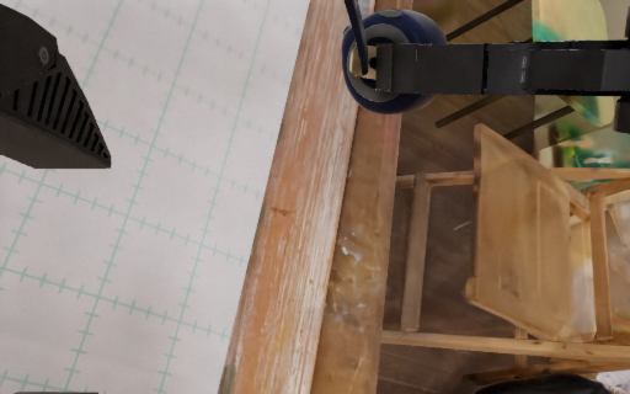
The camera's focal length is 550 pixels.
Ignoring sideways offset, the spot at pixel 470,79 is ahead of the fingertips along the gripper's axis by 66 mm.
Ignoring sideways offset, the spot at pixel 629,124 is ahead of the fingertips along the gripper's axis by 40 mm.
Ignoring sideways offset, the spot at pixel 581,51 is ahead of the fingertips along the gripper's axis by 42 mm.
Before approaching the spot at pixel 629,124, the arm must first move 221 mm right and 66 mm up.
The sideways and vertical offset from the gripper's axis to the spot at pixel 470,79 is 160 mm right and 97 mm up.
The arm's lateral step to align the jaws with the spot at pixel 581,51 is 204 mm right.
